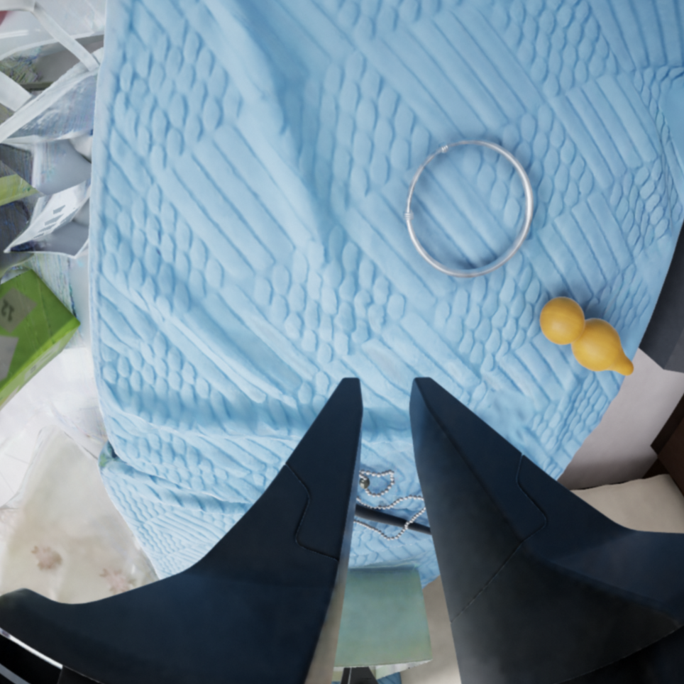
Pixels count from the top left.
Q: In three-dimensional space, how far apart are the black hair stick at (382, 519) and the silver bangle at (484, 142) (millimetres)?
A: They're about 257 mm apart.
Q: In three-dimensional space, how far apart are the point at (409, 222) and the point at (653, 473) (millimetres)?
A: They're about 1576 mm apart.
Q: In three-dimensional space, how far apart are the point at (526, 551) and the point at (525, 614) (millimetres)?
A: They're about 10 mm apart.
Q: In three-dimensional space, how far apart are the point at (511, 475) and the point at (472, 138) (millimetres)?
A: They're about 144 mm apart.
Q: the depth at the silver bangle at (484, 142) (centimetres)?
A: It's 13.2 cm away.
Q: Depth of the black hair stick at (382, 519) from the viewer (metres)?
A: I'd estimate 0.250 m.
